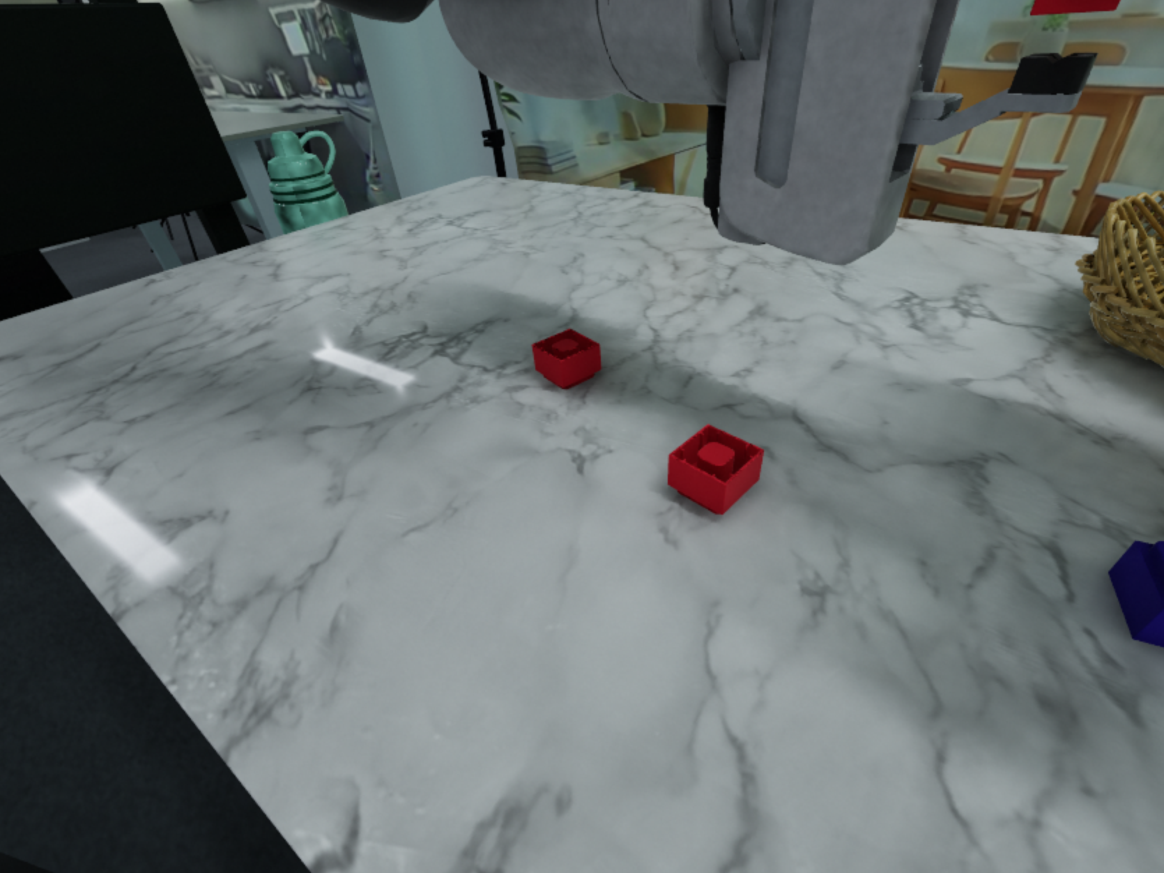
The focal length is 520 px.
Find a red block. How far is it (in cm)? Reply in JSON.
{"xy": [572, 359], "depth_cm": 32.4}
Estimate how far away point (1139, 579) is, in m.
0.189
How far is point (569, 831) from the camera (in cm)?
15.2
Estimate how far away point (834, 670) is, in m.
0.184
